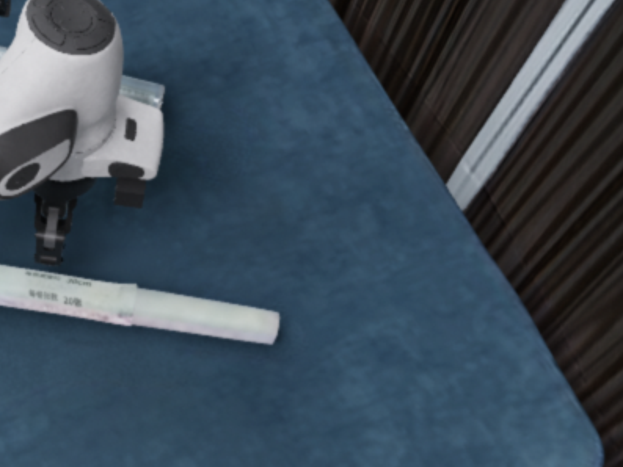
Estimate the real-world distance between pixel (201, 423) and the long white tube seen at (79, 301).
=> 18 centimetres.
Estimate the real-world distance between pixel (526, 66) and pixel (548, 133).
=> 8 centimetres.
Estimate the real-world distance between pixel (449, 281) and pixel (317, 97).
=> 27 centimetres.
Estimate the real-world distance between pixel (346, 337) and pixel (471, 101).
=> 44 centimetres.
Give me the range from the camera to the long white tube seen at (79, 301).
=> 134 centimetres.
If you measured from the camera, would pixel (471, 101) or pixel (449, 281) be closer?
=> Pixel (449, 281).
